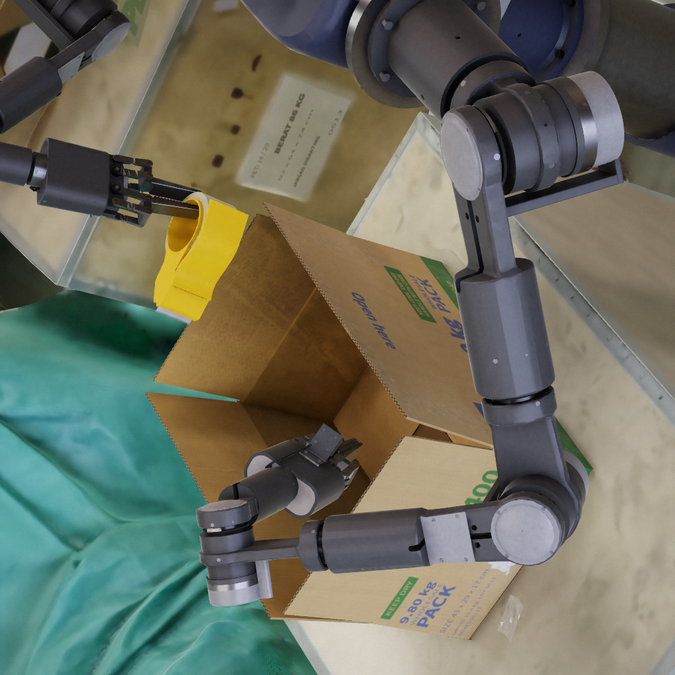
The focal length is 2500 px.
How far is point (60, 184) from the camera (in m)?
3.08
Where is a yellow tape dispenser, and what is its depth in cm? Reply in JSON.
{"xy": [191, 280], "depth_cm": 313.0}
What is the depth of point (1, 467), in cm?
385.0
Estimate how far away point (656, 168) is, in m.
4.14
